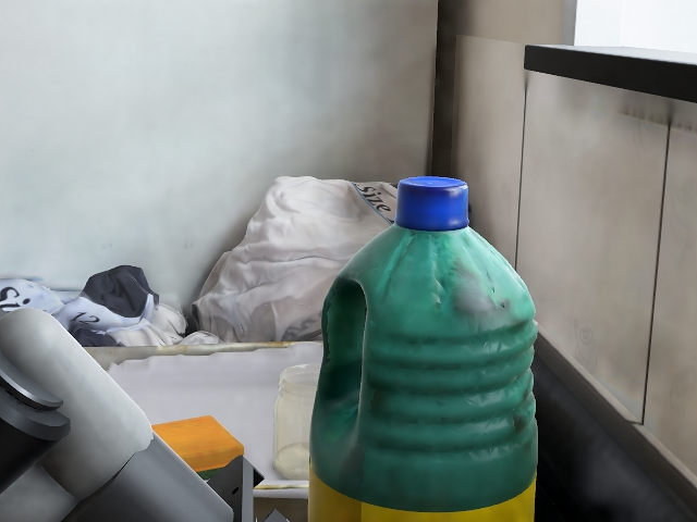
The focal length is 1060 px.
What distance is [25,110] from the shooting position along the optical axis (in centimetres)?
110.5

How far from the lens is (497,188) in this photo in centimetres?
105.6

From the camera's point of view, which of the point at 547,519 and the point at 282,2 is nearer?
the point at 547,519

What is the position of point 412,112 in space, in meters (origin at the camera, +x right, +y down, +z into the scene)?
(0.071, -0.166, 1.180)

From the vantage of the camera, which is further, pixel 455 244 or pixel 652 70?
pixel 652 70

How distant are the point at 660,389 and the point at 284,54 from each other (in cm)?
61.2

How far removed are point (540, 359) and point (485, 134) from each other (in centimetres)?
33.4

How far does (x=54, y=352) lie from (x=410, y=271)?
18.8 cm

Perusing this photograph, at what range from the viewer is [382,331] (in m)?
0.460

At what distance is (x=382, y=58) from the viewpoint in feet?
3.804

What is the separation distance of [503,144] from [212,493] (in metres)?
0.711

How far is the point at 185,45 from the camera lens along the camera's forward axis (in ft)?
3.669

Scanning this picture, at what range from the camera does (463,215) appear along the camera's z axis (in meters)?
0.483

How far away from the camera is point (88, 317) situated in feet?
3.467

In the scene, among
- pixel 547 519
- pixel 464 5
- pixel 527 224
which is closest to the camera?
pixel 547 519

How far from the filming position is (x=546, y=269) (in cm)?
90.8

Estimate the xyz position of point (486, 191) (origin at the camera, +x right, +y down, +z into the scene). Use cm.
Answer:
(14.3, -7.2, 109.7)
